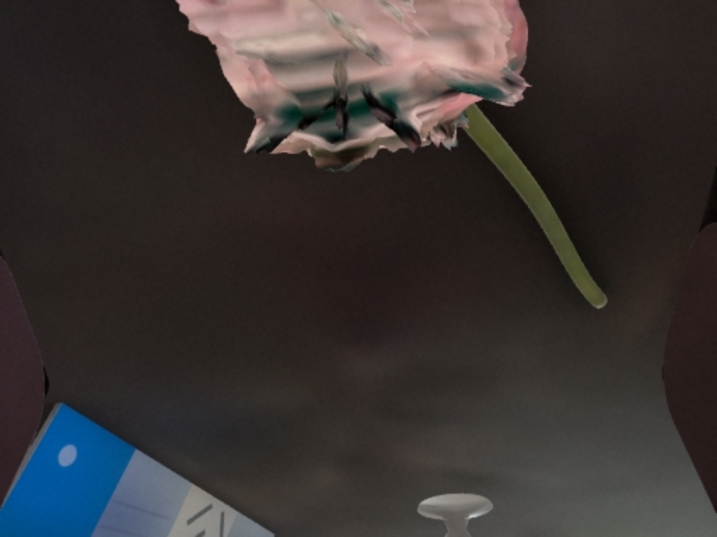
* **pixel (349, 270) distance from lens:** 9.6 in
* **the pink artificial flower @ (405, 97) vs the clear stemmed glass @ (455, 513) nearer camera:** the pink artificial flower
* **depth order pixel (429, 449) vs pixel (158, 123) - farther:** pixel (429, 449)
* **less depth (pixel (601, 211) vs pixel (527, 295)):** pixel (601, 211)
* **pixel (97, 52) depth value:** 6.6 in
* **estimated depth of pixel (447, 395):** 12.9 in
